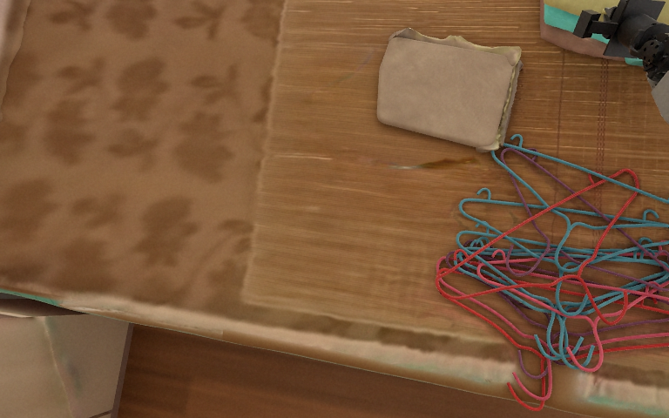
Q1. Point (11,9) or point (577,282): which one is farther away from the camera?
A1. It's point (11,9).

Q2. Along the viewing direction, how far away is the red hanger at (552,283), in meters?
A2. Estimated at 0.918 m.

Q3. I want to know how far the purple hanger at (546,238) is from the camera. Answer in meters.
A3. That's 0.971 m.

Q4. Range to point (471,128), in meters?
A4. 1.050 m.

